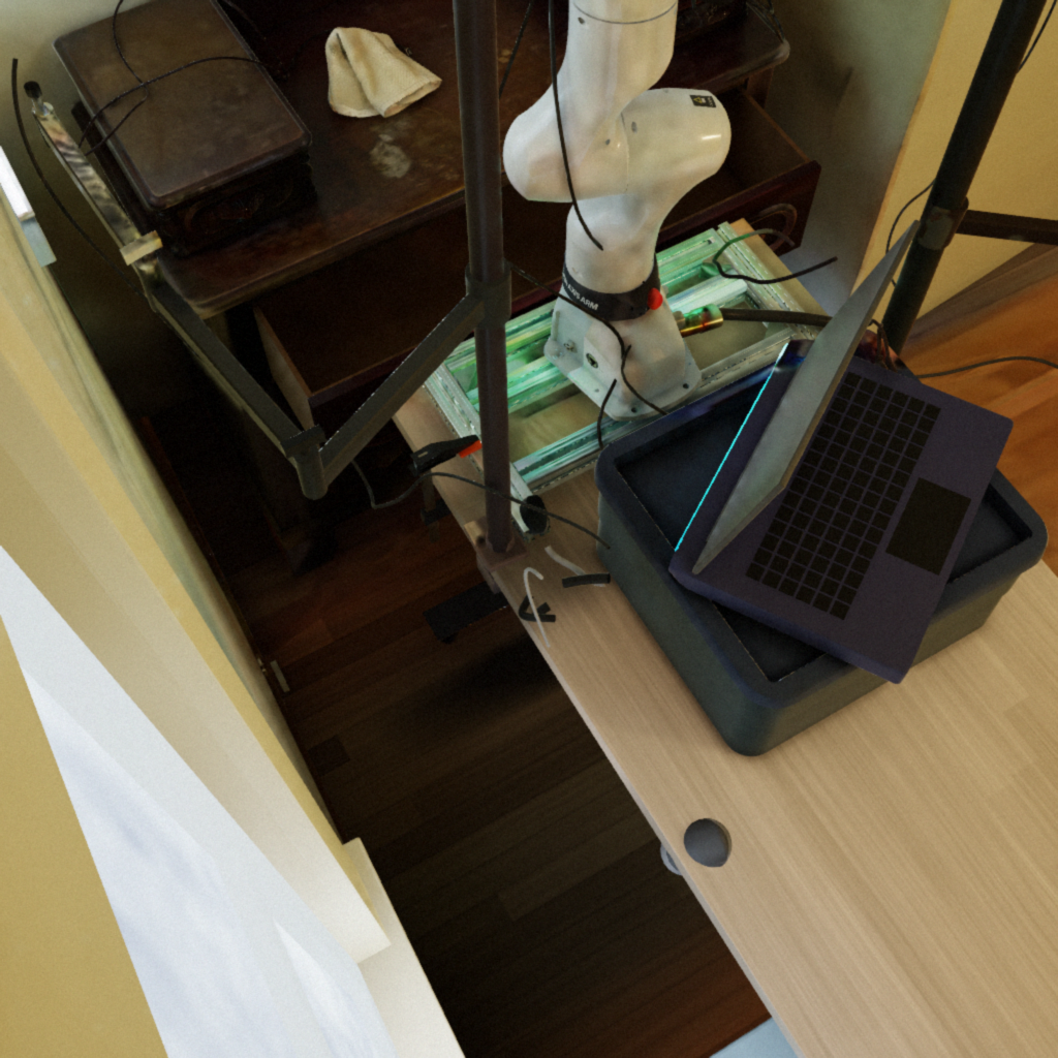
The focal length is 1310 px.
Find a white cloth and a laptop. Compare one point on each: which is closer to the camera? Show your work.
White cloth: at (369, 61), depth: about 199.1 cm
Laptop: at (825, 462), depth: about 144.5 cm
Depths: 144.5 < 199.1
Closer to the camera: laptop
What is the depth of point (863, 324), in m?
1.244
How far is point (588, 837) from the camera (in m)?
2.322
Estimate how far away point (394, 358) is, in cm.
182.9
